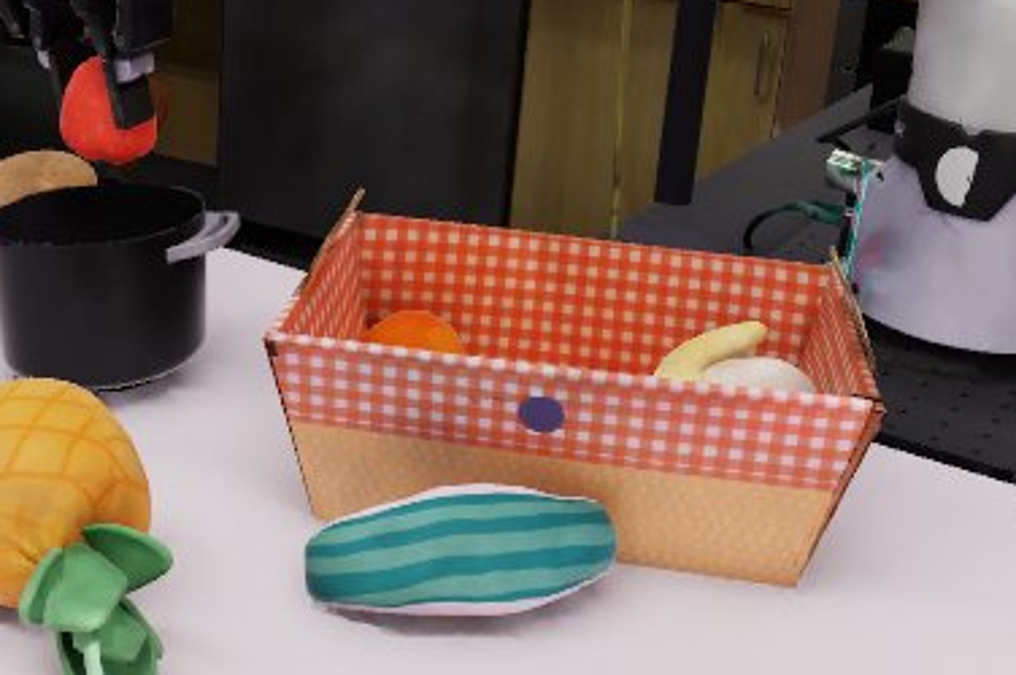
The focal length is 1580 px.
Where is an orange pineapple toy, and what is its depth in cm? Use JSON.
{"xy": [79, 508], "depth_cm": 60.5}
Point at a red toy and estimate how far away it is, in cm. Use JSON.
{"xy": [106, 147], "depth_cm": 80.8}
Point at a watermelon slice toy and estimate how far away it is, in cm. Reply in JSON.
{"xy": [514, 533], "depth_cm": 64.1}
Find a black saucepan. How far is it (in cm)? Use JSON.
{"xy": [120, 322], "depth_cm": 79.5}
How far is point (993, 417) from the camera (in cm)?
97.5
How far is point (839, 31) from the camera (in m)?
2.576
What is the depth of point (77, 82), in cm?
81.2
